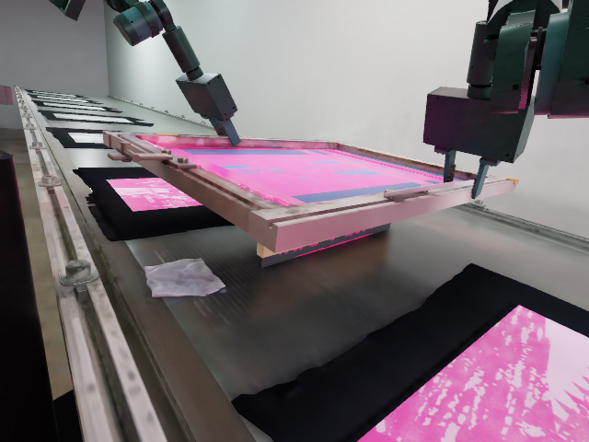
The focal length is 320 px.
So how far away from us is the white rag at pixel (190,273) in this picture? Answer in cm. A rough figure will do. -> Around 54 centimeters.
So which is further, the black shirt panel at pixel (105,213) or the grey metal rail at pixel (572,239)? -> The grey metal rail is deeper.
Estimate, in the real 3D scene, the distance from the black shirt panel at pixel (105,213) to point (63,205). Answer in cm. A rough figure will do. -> Close to 8 centimeters.
